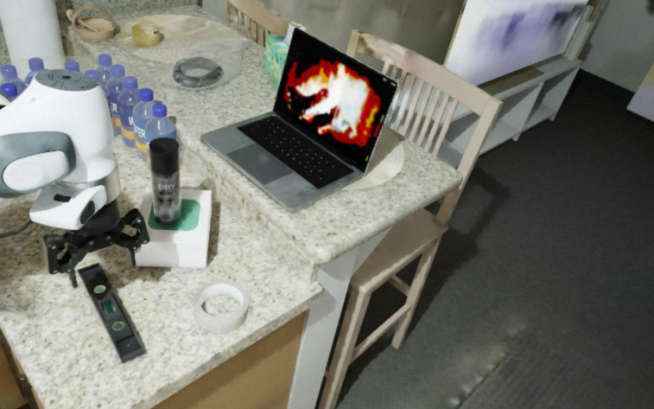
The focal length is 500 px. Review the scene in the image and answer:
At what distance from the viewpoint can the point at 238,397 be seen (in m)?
1.085

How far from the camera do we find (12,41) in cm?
134.5

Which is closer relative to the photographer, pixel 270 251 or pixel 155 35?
pixel 270 251

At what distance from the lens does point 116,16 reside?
5.212ft

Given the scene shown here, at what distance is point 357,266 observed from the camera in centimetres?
123.4

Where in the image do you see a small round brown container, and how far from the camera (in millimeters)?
[104, 35], 1434 millimeters

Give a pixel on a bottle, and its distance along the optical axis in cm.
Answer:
(164, 191), 92.8 cm

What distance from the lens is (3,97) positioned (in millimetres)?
647

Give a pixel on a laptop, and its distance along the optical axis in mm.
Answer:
(352, 101), 1096 mm

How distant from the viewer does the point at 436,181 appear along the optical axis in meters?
1.162

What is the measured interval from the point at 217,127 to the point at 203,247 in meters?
0.345

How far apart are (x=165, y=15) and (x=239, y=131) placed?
2.399 ft

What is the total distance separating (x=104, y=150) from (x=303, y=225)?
0.413 meters

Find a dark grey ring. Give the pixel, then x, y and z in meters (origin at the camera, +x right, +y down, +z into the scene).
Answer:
[219, 60], at (-0.296, -0.396, 1.394)

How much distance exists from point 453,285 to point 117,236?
69.78 inches

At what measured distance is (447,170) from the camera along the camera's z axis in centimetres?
120.4

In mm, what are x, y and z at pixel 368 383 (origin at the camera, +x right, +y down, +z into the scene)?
(150, 648, 1833)

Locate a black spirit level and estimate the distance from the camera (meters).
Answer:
[116, 334], 0.845 meters

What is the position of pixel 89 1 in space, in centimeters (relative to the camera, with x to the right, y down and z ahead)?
(-72.2, -61.7, 153.3)

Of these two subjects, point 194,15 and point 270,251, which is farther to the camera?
point 194,15

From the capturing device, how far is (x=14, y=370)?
1041mm

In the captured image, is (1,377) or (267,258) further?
(1,377)

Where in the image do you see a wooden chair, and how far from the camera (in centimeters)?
(396, 250), 139.6 centimeters
